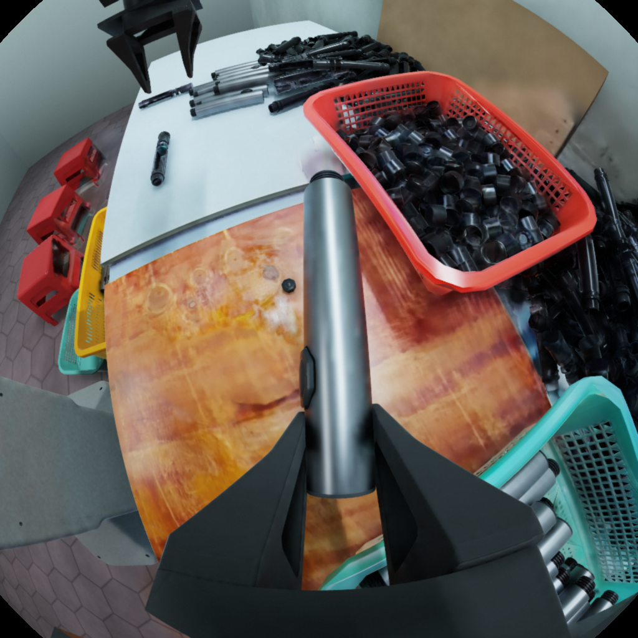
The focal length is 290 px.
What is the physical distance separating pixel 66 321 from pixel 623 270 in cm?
163.1

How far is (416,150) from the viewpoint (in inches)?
11.19

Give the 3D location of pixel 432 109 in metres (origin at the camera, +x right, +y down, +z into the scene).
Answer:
(0.174, -0.322, 0.344)

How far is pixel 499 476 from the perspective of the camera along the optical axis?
135mm

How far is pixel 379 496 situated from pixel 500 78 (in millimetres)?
651

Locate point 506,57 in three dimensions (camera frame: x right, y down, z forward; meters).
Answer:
(0.340, -0.473, 0.291)

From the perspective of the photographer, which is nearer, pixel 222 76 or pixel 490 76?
pixel 490 76

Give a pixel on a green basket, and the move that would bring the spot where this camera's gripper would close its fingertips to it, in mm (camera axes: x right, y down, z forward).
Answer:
[605,397], offset (227, 24, 37)

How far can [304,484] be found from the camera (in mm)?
92

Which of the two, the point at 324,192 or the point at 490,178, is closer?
the point at 324,192

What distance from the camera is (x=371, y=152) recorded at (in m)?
0.297

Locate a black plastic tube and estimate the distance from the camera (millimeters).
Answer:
[393, 68], 447 millimeters

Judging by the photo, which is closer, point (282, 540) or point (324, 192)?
point (282, 540)

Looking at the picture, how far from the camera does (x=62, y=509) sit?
7.18 inches

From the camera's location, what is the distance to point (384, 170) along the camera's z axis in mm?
294

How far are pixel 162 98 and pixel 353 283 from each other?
78.3 cm

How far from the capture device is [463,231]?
0.913 ft

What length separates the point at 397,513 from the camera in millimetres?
79

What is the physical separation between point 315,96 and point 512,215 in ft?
0.952

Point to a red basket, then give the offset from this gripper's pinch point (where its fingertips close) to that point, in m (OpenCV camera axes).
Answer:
(433,278), offset (0.080, -0.072, 0.098)
